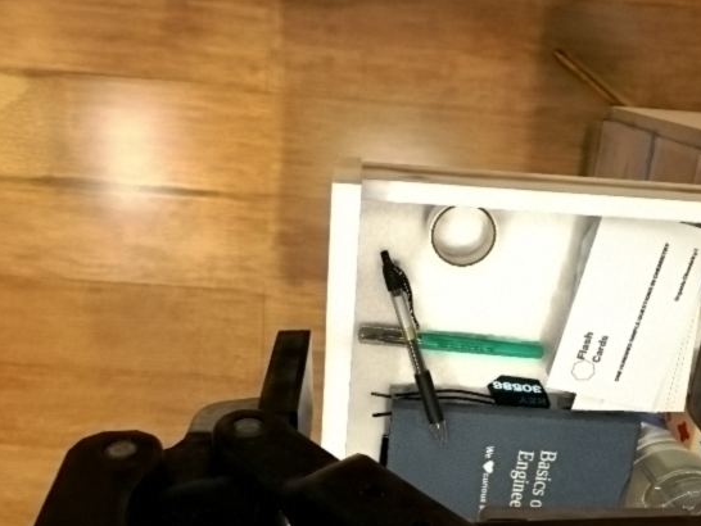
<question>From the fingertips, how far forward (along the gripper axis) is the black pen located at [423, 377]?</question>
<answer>28.3 centimeters</answer>
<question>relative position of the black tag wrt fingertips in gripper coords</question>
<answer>Right by 8.3 centimeters, then down by 18.7 centimeters, then forward by 30.9 centimeters</answer>
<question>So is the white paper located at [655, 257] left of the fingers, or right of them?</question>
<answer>Right</answer>
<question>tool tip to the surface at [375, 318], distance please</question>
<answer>34.3 centimeters</answer>
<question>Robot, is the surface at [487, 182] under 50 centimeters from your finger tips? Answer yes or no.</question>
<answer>Yes</answer>
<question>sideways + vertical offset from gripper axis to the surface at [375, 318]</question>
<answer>Left by 2.1 centimeters, then down by 13.3 centimeters</answer>
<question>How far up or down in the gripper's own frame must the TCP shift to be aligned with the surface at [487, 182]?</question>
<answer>Down by 2.6 centimeters</answer>
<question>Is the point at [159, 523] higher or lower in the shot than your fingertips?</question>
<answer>Lower</answer>
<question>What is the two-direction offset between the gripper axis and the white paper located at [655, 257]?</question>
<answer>Right by 15.6 centimeters, then down by 7.5 centimeters</answer>
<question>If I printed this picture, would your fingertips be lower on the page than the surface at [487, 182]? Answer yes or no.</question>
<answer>Yes</answer>
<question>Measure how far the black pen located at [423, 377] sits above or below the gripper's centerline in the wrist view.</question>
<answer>Down by 16.3 centimeters</answer>
